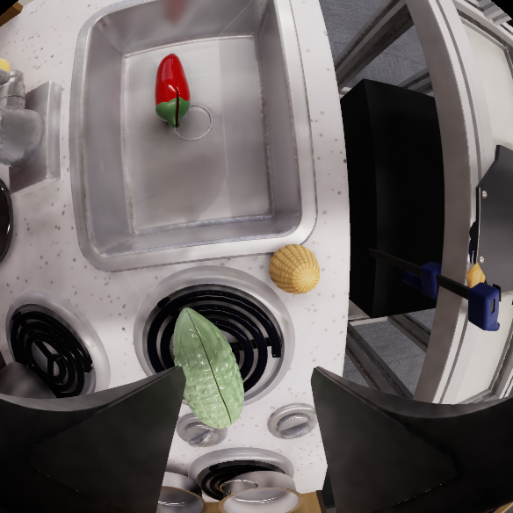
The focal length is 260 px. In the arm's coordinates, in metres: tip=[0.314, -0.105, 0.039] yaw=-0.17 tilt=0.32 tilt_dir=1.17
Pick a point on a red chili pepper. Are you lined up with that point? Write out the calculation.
Red chili pepper: pixel (173, 91)
Going straight down, the gripper lands at: (242, 319)
Error right in the image ≈ -0.056 m
Error up in the image ≈ 0.180 m
Image right, in the arm's axes = (cos(yaw), sin(yaw)) = (cos(-0.17), sin(-0.17)) = (0.986, -0.169)
Image up, in the arm's axes = (-sin(yaw), cos(yaw)) = (0.169, 0.986)
Move = error right × image right + error up × image up = -0.056 × (0.986, -0.169) + 0.180 × (0.169, 0.986) = (-0.025, 0.187) m
New position = tip + move = (0.314, -0.105) + (-0.025, 0.187) = (0.289, 0.082) m
Distance to move = √((-0.025)² + 0.187²) = 0.189 m
Lined up (within 0.02 m)? 0.189 ≥ 0.02, so no
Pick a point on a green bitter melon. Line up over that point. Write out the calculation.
Green bitter melon: pixel (209, 373)
Going straight down, the gripper lands at: (242, 319)
Error right in the image ≈ -0.021 m
Error up in the image ≈ -0.019 m
Image right, in the arm's axes = (cos(yaw), sin(yaw)) = (cos(-0.17), sin(-0.17)) = (0.986, -0.169)
Image up, in the arm's axes = (-sin(yaw), cos(yaw)) = (0.169, 0.986)
Move = error right × image right + error up × image up = -0.021 × (0.986, -0.169) + (-0.019) × (0.169, 0.986) = (-0.024, -0.015) m
New position = tip + move = (0.314, -0.105) + (-0.024, -0.015) = (0.290, -0.120) m
Distance to move = √((-0.024)² + (-0.015)²) = 0.028 m
Lined up before the move (within 0.02 m)? 0.028 ≥ 0.02, so no
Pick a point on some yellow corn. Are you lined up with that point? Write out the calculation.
Yellow corn: pixel (301, 267)
Going straight down, the gripper lands at: (242, 319)
Error right in the image ≈ 0.035 m
Error up in the image ≈ 0.040 m
Image right, in the arm's axes = (cos(yaw), sin(yaw)) = (cos(-0.17), sin(-0.17)) = (0.986, -0.169)
Image up, in the arm's axes = (-sin(yaw), cos(yaw)) = (0.169, 0.986)
Move = error right × image right + error up × image up = 0.035 × (0.986, -0.169) + 0.040 × (0.169, 0.986) = (0.041, 0.034) m
New position = tip + move = (0.314, -0.105) + (0.041, 0.034) = (0.355, -0.071) m
Distance to move = √(0.041² + 0.034²) = 0.053 m
Lined up (within 0.02 m)? 0.053 ≥ 0.02, so no
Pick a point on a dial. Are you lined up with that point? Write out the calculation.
Dial: pixel (303, 422)
Going straight down, the gripper lands at: (242, 319)
Error right in the image ≈ 0.056 m
Error up in the image ≈ -0.116 m
Image right, in the arm's axes = (cos(yaw), sin(yaw)) = (cos(-0.17), sin(-0.17)) = (0.986, -0.169)
Image up, in the arm's axes = (-sin(yaw), cos(yaw)) = (0.169, 0.986)
Move = error right × image right + error up × image up = 0.056 × (0.986, -0.169) + (-0.116) × (0.169, 0.986) = (0.036, -0.124) m
New position = tip + move = (0.314, -0.105) + (0.036, -0.124) = (0.350, -0.229) m
Distance to move = √(0.036² + (-0.124)²) = 0.129 m
Lined up (within 0.02 m)? 0.129 ≥ 0.02, so no
